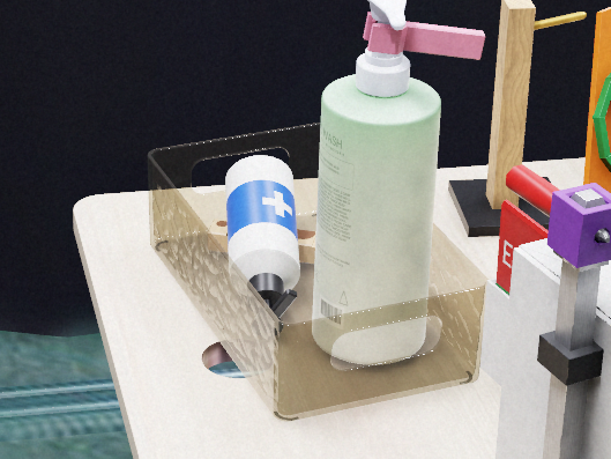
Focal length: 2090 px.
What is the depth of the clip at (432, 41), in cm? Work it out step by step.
Real size ~ 7.8 cm
Opposite edges: (363, 30), (482, 50)
Apparent size = sqrt((482 - 363)**2 + (50 - 30)**2) = 121 px
Depth = focal length * real size / apparent size = 2090 * 7.8 / 121 = 134.7 cm
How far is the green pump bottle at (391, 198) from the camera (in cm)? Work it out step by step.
Real size ~ 7.7 cm
Opposite edges: (317, 195), (434, 200)
Apparent size = sqrt((434 - 317)**2 + (200 - 195)**2) = 117 px
Depth = focal length * real size / apparent size = 2090 * 7.7 / 117 = 137.5 cm
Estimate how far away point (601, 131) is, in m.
1.202
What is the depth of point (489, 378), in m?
1.405
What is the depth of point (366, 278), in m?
1.379
